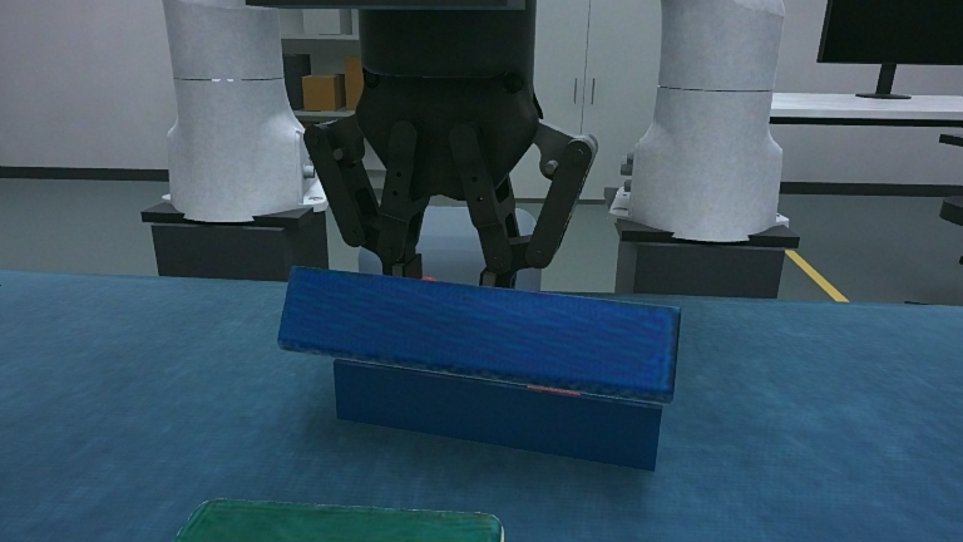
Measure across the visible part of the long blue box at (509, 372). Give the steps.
Physical span ≈ 15.8 cm
Edge pixels: (279, 347), (674, 390)
Span in pixels = √((674 − 279)² + (390 − 347)²) = 397 px
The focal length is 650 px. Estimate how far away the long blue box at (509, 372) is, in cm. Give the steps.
Distance from the camera = focal length × physical span ÷ span in pixels = 650 × 15.8 ÷ 397 = 25.9 cm
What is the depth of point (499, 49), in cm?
25.3
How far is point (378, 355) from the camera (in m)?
0.260
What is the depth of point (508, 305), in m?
0.252
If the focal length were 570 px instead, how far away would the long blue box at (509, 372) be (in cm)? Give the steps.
Distance from the camera = focal length × physical span ÷ span in pixels = 570 × 15.8 ÷ 397 = 22.7 cm
